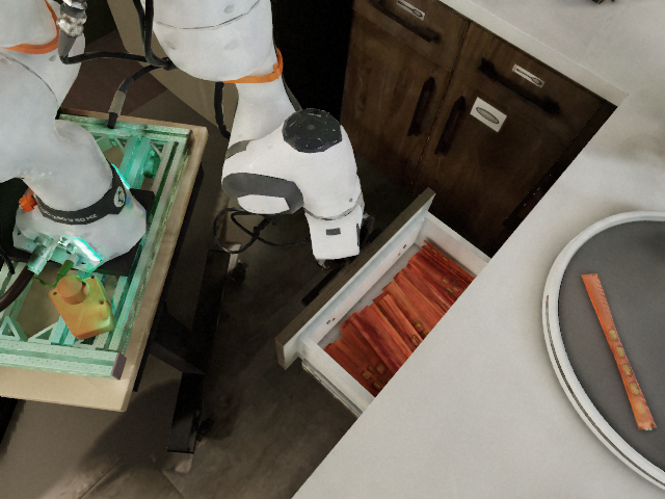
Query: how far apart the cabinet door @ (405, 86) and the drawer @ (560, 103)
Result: 46.5 cm
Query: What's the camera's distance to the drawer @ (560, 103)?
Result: 110.5 cm
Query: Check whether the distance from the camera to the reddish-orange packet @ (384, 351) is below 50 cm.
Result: no
